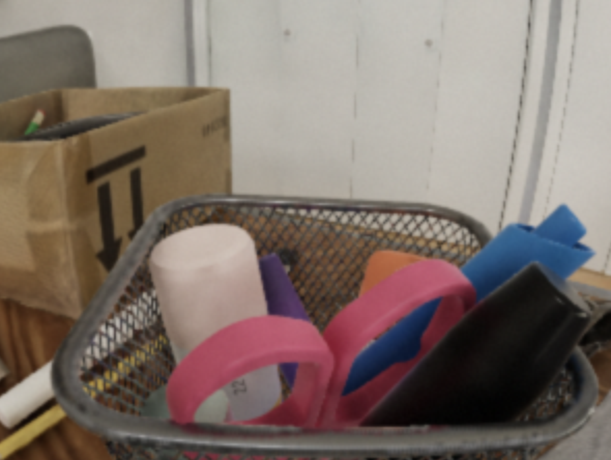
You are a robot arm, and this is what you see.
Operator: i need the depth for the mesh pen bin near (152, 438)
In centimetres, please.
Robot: The camera is 6.3 centimetres from the mesh pen bin near (152, 438).
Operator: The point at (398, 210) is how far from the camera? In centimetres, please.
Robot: Its depth is about 15.0 centimetres.
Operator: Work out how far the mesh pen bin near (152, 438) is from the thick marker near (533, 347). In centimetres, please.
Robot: It comes to 6.0 centimetres.
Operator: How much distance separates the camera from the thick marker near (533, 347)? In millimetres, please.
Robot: 71 millimetres from the camera.
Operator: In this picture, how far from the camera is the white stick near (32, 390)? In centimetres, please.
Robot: It's about 19.0 centimetres away.
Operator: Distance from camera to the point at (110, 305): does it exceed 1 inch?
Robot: Yes
